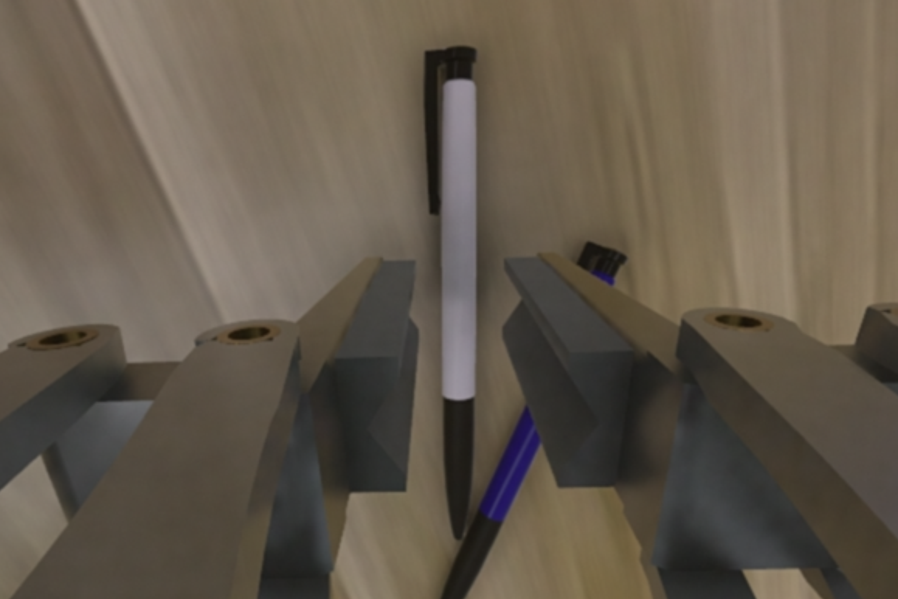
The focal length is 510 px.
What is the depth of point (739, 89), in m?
0.141
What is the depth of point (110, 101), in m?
0.122
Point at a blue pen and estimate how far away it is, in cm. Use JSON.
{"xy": [461, 568], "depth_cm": 17.0}
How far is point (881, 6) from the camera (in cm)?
13.9
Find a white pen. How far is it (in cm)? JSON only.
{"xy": [459, 96], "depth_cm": 12.4}
